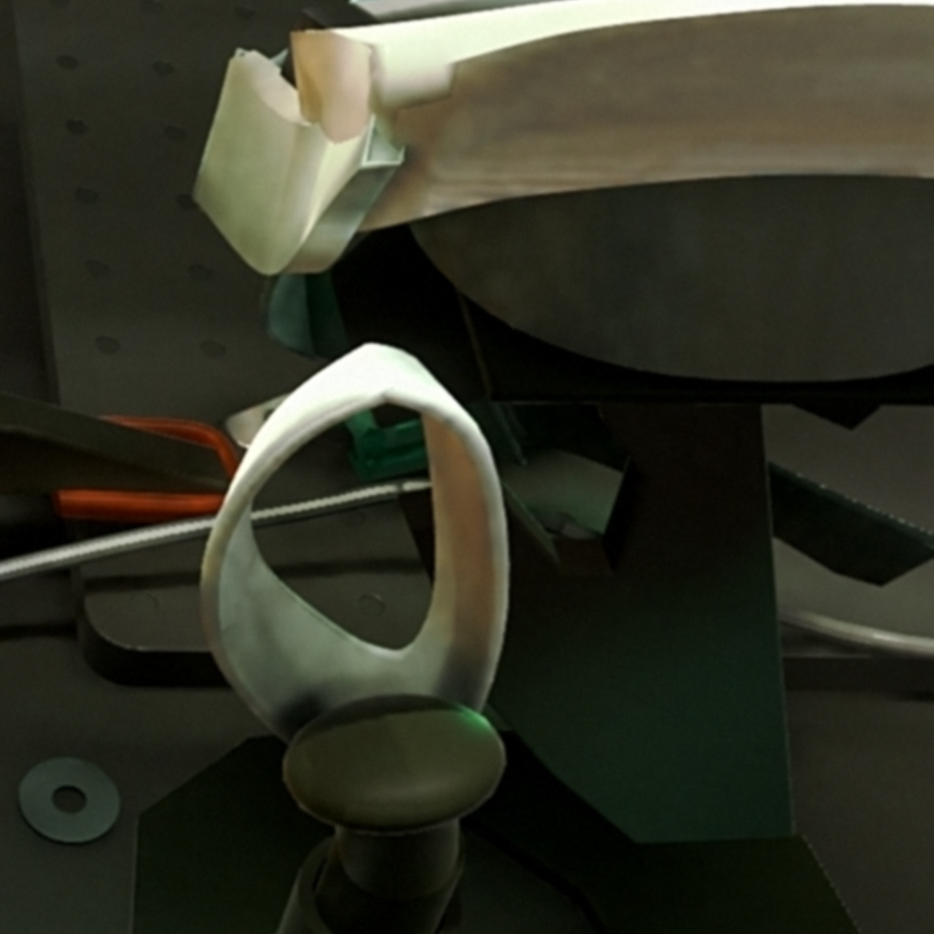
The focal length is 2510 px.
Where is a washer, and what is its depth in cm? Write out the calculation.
Pixel: (64, 774)
Endpoints: (17, 801), (119, 801)
Size in the image = 119 - 17 = 102 px
Real size ≈ 2.1 cm
Distance = focal length * real size / size in the image = 2510 * 2.1 / 102 = 51.7 cm
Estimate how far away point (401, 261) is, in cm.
43.7
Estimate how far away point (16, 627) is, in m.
0.55
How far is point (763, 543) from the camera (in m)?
0.48
